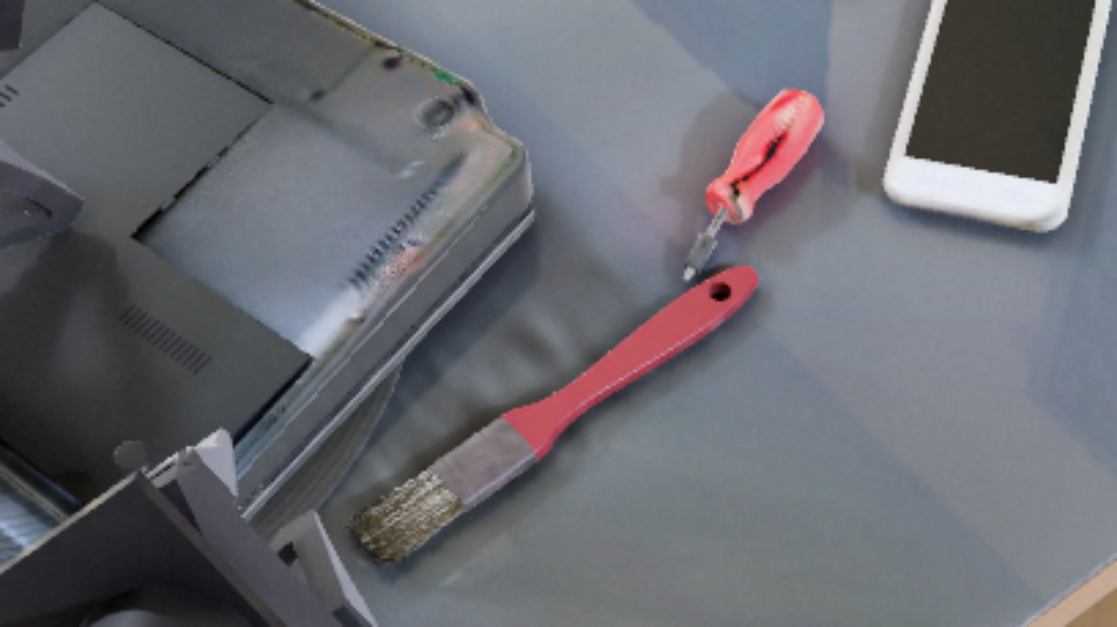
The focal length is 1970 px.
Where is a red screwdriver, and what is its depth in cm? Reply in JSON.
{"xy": [726, 201], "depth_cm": 79.6}
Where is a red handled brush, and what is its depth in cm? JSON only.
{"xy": [691, 318], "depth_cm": 77.3}
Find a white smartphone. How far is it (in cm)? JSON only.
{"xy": [976, 86], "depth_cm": 82.4}
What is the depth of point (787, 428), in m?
0.745
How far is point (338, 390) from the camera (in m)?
0.755
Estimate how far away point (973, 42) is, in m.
0.839
